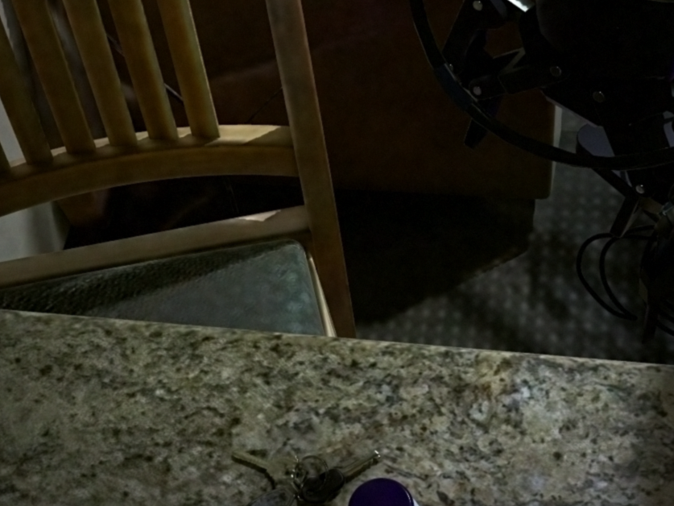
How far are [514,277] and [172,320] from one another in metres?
0.89

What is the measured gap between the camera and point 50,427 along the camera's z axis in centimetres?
100.7

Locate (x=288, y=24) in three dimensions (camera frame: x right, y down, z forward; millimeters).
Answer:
(-47, -221, 1322)

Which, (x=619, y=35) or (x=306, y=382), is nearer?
(x=619, y=35)

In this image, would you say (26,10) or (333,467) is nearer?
(333,467)

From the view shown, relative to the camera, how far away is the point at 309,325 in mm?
1447

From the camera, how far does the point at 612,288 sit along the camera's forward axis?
2.17 m

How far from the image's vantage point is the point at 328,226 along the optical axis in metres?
1.54

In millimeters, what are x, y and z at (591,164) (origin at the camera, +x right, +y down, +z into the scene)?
(108, -37, 579)

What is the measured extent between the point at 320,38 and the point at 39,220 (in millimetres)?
528

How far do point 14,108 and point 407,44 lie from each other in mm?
674

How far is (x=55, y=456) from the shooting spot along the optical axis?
0.99 m

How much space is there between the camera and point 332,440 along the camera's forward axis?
38.50 inches

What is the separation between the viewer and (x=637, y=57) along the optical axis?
618 mm

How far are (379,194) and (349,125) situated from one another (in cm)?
28.2

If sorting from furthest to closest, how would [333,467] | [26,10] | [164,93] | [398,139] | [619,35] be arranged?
[398,139], [164,93], [26,10], [333,467], [619,35]

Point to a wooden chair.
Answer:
(228,257)

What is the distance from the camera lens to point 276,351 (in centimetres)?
102.6
